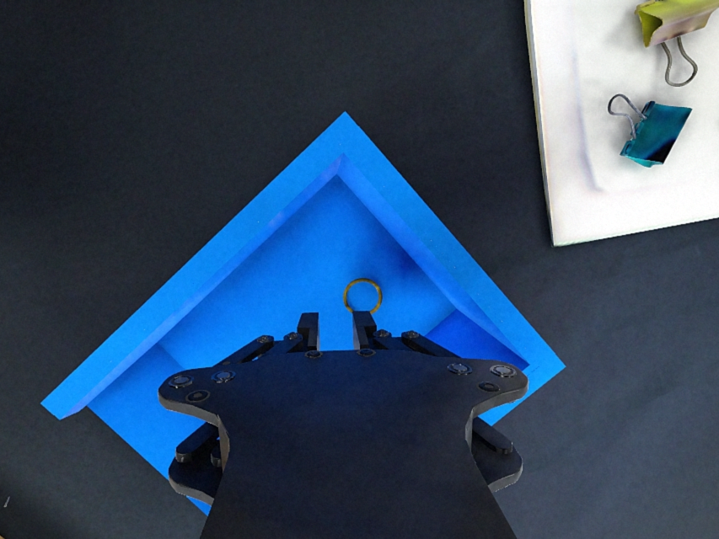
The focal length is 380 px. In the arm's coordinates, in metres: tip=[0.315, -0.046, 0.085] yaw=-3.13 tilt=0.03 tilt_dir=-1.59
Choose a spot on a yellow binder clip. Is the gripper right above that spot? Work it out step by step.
Yellow binder clip: at (672, 17)
Going straight down, the gripper lands at: (334, 306)
Error right in the picture ~ 0.146 m
Error up in the picture ~ 0.133 m
Picture right, in the arm's axes = (cos(yaw), sin(yaw)) = (cos(-3.13), sin(-3.13)) = (-1.000, -0.012)
Picture up, in the arm's axes = (-sin(yaw), cos(yaw)) = (0.012, -1.000)
Move = error right * picture right + error up * picture up = 0.146 * (-1.000, -0.012) + 0.133 * (0.012, -1.000) = (-0.144, -0.135) m
Goal = tip + move = (0.315, -0.046) + (-0.144, -0.135) = (0.171, -0.181) m
Distance to move = sqrt((-0.144)**2 + (-0.135)**2) = 0.197 m
Lined up (within 0.02 m)? 0.197 >= 0.02, so no
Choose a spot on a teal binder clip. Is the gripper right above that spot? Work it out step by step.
Teal binder clip: at (651, 136)
Going straight down, the gripper lands at: (334, 306)
Error right in the picture ~ 0.150 m
Error up in the picture ~ 0.085 m
Picture right, in the arm's axes = (cos(yaw), sin(yaw)) = (cos(-3.13), sin(-3.13)) = (-1.000, -0.012)
Picture up, in the arm's axes = (-sin(yaw), cos(yaw)) = (0.012, -1.000)
Move = error right * picture right + error up * picture up = 0.150 * (-1.000, -0.012) + 0.085 * (0.012, -1.000) = (-0.149, -0.087) m
Goal = tip + move = (0.315, -0.046) + (-0.149, -0.087) = (0.166, -0.133) m
Distance to move = sqrt((-0.149)**2 + (-0.087)**2) = 0.173 m
Lined up (within 0.02 m)? 0.173 >= 0.02, so no
